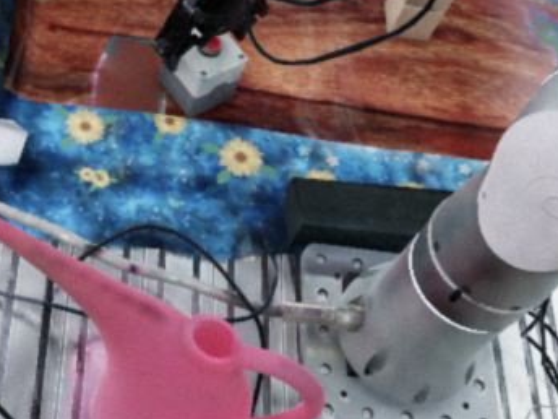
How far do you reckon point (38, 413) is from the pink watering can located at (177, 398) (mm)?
196
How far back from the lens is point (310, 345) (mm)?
997
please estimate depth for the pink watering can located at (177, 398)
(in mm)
757
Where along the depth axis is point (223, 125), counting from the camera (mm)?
1132
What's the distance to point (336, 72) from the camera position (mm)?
1229
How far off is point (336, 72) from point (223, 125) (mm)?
194
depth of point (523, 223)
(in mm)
713
